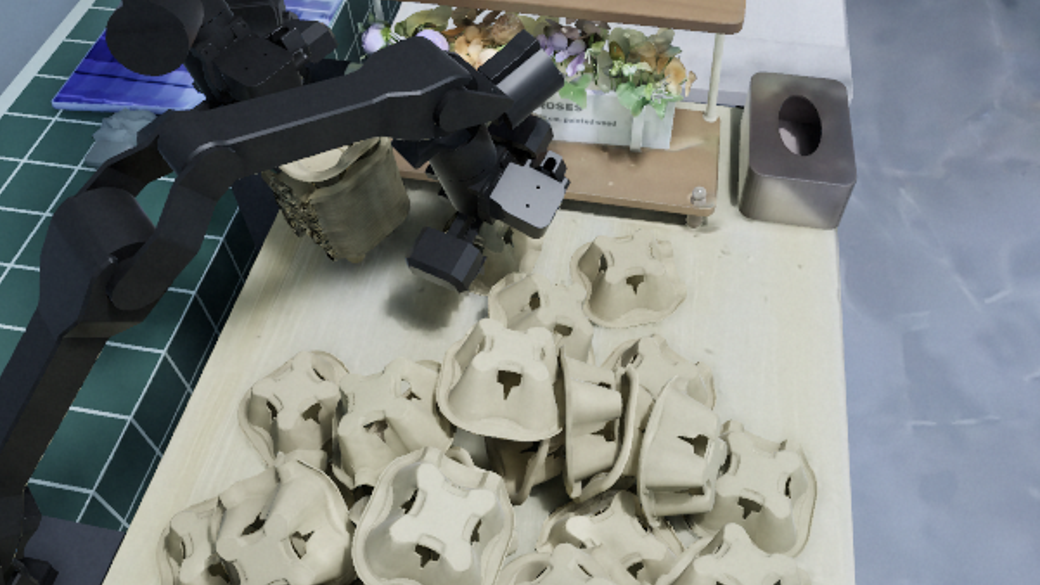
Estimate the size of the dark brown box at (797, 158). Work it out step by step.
Actual span ≈ 17.2 cm
Edges: (791, 224), (806, 76)
Apparent span = √((806 − 791)² + (224 − 76)²) = 149 px
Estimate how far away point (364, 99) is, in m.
0.627
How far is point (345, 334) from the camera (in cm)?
87.5
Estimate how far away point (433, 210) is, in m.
0.976
